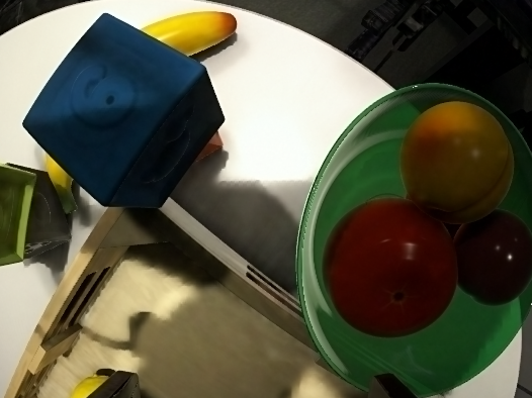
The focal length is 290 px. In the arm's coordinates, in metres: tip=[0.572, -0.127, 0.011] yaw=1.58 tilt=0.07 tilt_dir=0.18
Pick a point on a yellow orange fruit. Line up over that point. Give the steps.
Yellow orange fruit: at (457, 162)
Going straight down, the gripper lands at: (254, 301)
Gap right in the picture ≈ 0.080 m
Gap up in the picture ≈ 0.077 m
Picture right, in the arm's axes = (cos(yaw), sin(yaw)) = (cos(1.58), sin(1.58)) = (-0.009, 1.000)
Picture up, in the arm's axes = (-sin(yaw), cos(yaw)) = (-1.000, -0.009)
Move = gap right * picture right + gap up * picture up = 0.080 * (-0.009, 1.000) + 0.077 * (-1.000, -0.009) = (-0.078, 0.079) m
New position = tip + move = (0.572, -0.127) + (-0.078, 0.079) = (0.494, -0.048) m
Length of the move = sqrt((-0.078)^2 + 0.079^2) = 0.111 m
Lined up to begin with (within 0.02 m)? 0.111 >= 0.02, so no
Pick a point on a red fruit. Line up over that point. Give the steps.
Red fruit: at (405, 249)
Going straight down, the gripper lands at: (254, 301)
Gap right in the picture ≈ 0.064 m
Gap up in the picture ≈ 0.042 m
Picture right, in the arm's axes = (cos(yaw), sin(yaw)) = (cos(1.58), sin(1.58)) = (-0.009, 1.000)
Picture up, in the arm's axes = (-sin(yaw), cos(yaw)) = (-1.000, -0.009)
Move = gap right * picture right + gap up * picture up = 0.064 * (-0.009, 1.000) + 0.042 * (-1.000, -0.009) = (-0.043, 0.064) m
New position = tip + move = (0.572, -0.127) + (-0.043, 0.064) = (0.529, -0.063) m
Length of the move = sqrt((-0.043)^2 + 0.064^2) = 0.077 m
Lined up to begin with (within 0.02 m)? 0.077 >= 0.02, so no
